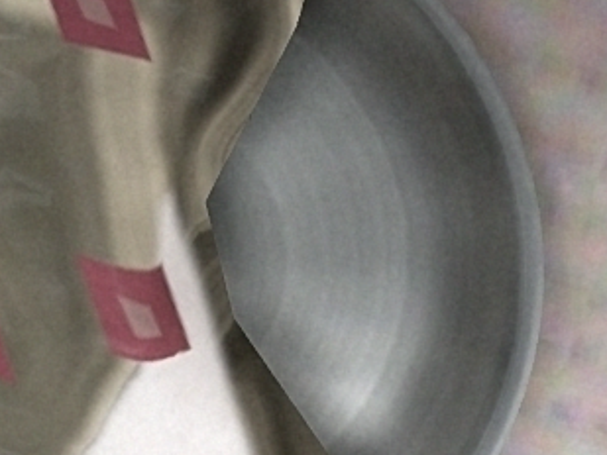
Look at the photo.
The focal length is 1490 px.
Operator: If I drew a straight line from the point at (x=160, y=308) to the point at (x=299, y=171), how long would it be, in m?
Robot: It comes to 0.045 m.
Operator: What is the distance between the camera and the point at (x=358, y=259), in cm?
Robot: Somewhere near 25.6 cm.
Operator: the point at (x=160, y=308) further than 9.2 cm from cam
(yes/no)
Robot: Yes
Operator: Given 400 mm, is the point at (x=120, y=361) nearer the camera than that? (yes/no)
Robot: Yes
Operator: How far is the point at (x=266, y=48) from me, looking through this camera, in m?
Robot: I'd say 0.226 m.
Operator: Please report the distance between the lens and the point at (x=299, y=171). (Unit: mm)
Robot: That's 252 mm.
